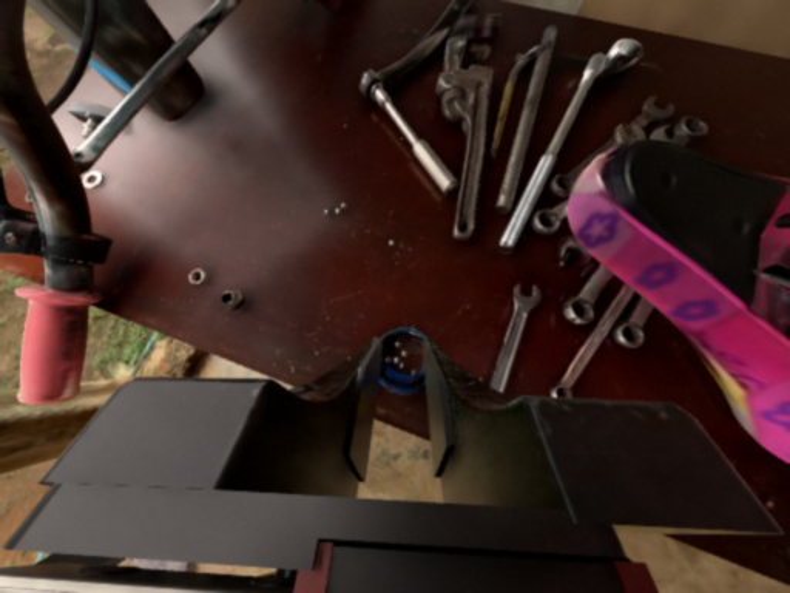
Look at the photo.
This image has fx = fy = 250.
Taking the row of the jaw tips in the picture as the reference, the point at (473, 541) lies below it.
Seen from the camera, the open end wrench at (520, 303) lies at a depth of 179 millimetres.
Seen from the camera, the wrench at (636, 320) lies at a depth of 174 millimetres.
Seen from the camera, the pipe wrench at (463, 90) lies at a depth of 206 millimetres.
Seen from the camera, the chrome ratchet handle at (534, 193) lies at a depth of 189 millimetres.
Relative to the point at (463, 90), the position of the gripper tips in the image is lower.
